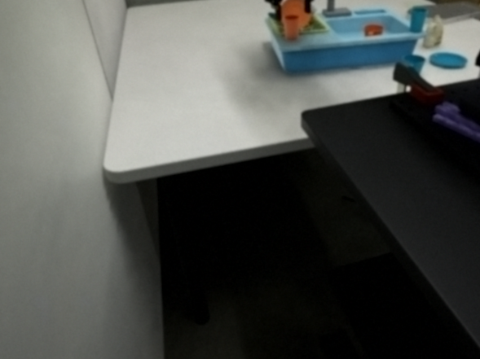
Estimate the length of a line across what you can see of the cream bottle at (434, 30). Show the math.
Actual size ≈ 9.3 cm
Opposite edges: (430, 47), (438, 15)
Apparent size = √((438 - 430)² + (47 - 15)²) = 33 px
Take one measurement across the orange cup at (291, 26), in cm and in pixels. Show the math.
Actual size ≈ 6.9 cm
Opposite edges: (291, 14), (291, 40)
Apparent size = 40 - 14 = 26 px
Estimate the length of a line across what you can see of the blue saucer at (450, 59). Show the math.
Actual size ≈ 9.7 cm
Opposite edges: (430, 59), (467, 59)
Apparent size = 467 - 430 = 37 px
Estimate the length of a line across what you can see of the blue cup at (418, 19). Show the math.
Actual size ≈ 6.9 cm
Opposite edges: (417, 33), (419, 7)
Apparent size = √((419 - 417)² + (33 - 7)²) = 26 px
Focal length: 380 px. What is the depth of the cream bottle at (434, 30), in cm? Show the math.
Depth = focal length · actual size / apparent size = 380 · 9.3 / 33 = 107.1 cm
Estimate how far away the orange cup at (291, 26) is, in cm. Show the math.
Depth = focal length · actual size / apparent size = 380 · 6.9 / 26 = 100.8 cm
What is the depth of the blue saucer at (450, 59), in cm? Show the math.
Depth = focal length · actual size / apparent size = 380 · 9.7 / 37 = 99.6 cm
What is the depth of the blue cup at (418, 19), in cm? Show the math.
Depth = focal length · actual size / apparent size = 380 · 6.9 / 26 = 100.8 cm
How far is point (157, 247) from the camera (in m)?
1.32
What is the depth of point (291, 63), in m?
1.00
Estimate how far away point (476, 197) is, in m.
0.46
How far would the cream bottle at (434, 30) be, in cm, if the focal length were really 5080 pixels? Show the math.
Depth = focal length · actual size / apparent size = 5080 · 9.3 / 33 = 1431.6 cm
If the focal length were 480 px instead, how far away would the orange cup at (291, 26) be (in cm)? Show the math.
Depth = focal length · actual size / apparent size = 480 · 6.9 / 26 = 127.4 cm
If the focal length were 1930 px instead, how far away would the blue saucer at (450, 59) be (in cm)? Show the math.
Depth = focal length · actual size / apparent size = 1930 · 9.7 / 37 = 506.0 cm
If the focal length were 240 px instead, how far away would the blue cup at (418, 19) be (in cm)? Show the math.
Depth = focal length · actual size / apparent size = 240 · 6.9 / 26 = 63.7 cm
